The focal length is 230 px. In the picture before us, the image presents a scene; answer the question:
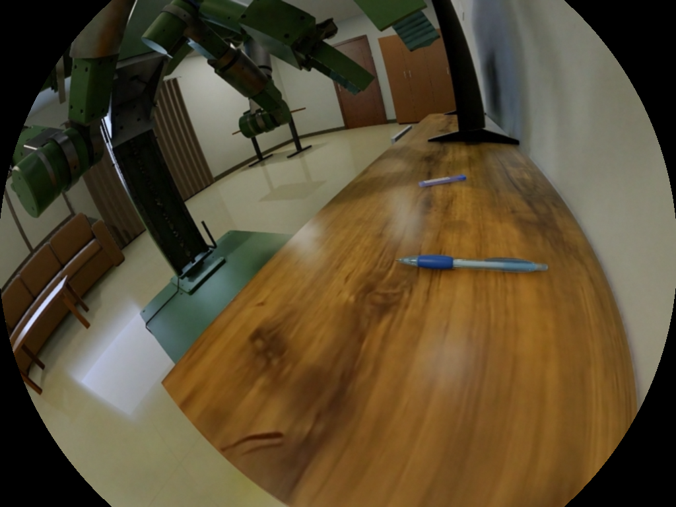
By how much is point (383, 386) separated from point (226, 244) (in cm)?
83.7

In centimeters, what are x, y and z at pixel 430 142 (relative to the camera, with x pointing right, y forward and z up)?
(24.6, 53.9, 29.5)

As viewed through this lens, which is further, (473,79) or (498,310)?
(473,79)

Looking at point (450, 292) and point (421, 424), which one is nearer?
point (421, 424)

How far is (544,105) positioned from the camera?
220 millimetres

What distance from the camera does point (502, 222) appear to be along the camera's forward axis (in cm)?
20.5

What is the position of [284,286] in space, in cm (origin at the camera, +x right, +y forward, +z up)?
(-5.0, 21.2, -3.0)

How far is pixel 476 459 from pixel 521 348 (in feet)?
0.235

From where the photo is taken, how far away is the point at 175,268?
1.907 ft

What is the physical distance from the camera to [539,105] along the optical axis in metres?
0.241

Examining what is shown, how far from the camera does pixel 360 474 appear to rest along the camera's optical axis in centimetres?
7.8

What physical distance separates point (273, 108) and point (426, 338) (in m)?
0.493

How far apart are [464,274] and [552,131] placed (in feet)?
1.030

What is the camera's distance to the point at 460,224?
221 mm

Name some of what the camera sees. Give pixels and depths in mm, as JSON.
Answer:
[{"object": "black television", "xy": [471, 106], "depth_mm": 391}, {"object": "blue mechanical pencil", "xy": [449, 264], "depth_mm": 170}]

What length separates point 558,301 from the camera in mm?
116

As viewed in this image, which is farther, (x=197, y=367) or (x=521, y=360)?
(x=197, y=367)

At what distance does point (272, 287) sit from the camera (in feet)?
0.703
